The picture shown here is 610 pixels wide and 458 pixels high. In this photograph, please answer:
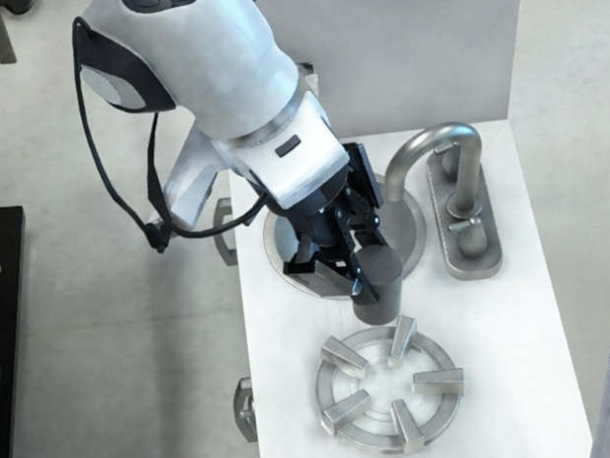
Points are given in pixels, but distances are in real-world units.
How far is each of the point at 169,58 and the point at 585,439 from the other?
560 mm

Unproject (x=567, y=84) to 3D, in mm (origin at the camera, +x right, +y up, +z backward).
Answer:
(381, 209, -2265)

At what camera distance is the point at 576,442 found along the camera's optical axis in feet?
4.632

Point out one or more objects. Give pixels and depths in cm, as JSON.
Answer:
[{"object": "toy tap knob", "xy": [478, 239], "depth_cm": 150.0}]

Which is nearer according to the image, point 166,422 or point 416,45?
point 416,45

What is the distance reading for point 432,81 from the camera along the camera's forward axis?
1.585 metres

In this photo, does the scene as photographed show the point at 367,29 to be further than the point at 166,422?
No

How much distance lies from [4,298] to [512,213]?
75.0 centimetres

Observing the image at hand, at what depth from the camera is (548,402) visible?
143.8cm

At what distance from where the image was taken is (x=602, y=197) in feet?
7.019

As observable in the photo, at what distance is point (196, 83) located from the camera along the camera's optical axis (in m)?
1.121

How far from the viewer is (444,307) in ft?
4.938

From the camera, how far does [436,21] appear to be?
151.5 centimetres

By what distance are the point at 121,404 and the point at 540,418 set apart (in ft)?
2.315

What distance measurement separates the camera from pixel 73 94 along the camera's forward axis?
2.290 meters

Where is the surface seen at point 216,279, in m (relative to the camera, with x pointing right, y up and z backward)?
(-0.119, -0.068, -2.080)

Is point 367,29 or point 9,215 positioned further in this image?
point 9,215
